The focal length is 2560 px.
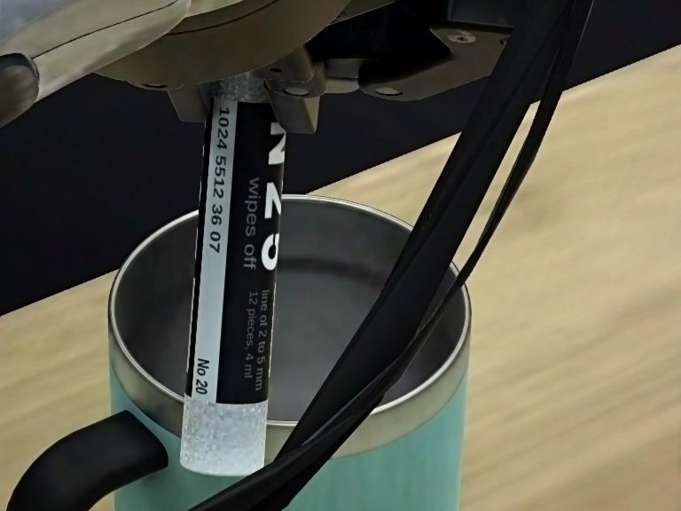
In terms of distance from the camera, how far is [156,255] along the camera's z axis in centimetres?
65.0

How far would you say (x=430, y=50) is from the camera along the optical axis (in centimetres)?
47.8

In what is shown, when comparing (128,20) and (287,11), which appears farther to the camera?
(287,11)

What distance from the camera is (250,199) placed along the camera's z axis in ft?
1.780

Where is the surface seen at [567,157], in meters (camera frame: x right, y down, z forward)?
(0.077, -0.033, 0.870)

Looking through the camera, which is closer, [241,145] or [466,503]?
[241,145]

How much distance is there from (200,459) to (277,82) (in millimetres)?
95

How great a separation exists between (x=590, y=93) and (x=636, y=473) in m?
0.193

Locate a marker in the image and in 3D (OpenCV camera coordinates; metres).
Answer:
(221,394), at (-0.026, 0.030, 0.549)

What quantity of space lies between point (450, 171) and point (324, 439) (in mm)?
43

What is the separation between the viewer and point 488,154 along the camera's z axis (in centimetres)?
36.7

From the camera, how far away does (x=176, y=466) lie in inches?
24.11

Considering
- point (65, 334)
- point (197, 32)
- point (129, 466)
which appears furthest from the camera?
point (65, 334)

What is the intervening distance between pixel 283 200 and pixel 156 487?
0.086 m

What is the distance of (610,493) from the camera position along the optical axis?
29.23 inches

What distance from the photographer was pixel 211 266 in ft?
1.791

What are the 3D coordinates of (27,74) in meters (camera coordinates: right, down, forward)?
(-0.042, -0.024, 0.344)

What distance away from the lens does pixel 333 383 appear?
0.369m
